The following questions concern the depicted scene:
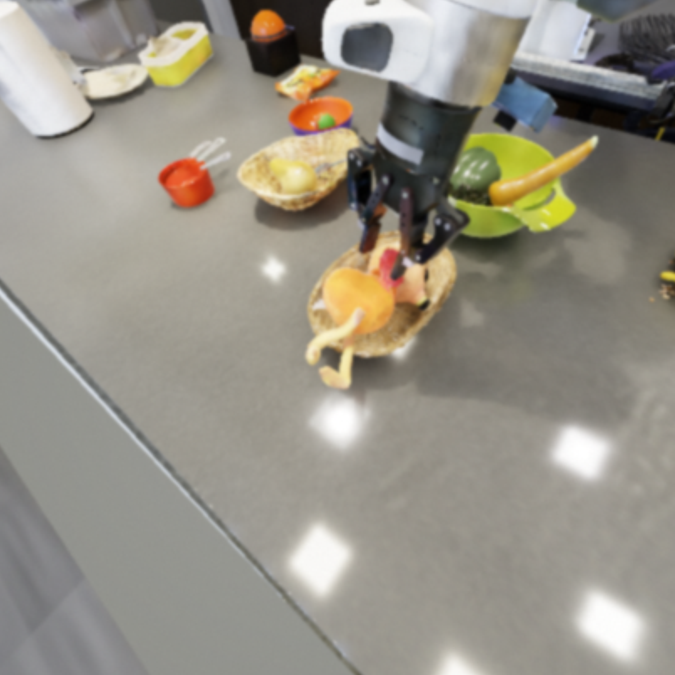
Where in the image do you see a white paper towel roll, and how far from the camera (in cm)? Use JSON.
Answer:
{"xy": [10, 74], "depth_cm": 82.9}

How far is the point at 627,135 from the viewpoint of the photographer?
638 mm

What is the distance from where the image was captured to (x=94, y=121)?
3.171ft

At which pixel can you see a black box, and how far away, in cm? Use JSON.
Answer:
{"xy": [276, 49], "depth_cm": 93.8}

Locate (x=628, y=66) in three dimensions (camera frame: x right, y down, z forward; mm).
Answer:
(647, -595, 720)

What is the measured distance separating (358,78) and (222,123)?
374 millimetres

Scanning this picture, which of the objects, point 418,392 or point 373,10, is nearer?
point 373,10

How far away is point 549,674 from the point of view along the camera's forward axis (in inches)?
10.38

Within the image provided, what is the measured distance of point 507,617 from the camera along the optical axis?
11.36 inches

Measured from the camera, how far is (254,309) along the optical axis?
0.534 meters

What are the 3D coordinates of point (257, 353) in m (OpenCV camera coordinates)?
(-0.110, 0.026, 0.489)

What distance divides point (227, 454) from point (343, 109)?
742 millimetres

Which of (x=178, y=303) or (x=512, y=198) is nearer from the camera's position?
(x=512, y=198)

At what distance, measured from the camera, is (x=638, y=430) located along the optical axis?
353 mm

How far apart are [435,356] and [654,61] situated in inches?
35.71

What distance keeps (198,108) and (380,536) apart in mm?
1072

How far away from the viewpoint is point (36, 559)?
126.0 cm

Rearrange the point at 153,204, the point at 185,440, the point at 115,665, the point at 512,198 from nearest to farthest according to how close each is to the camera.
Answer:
1. the point at 185,440
2. the point at 512,198
3. the point at 153,204
4. the point at 115,665

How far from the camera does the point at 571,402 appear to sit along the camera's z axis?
15.03 inches

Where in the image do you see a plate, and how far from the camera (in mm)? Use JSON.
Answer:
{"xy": [133, 81], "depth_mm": 1065}

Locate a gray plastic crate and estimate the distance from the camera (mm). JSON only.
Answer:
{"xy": [113, 5], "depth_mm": 1133}
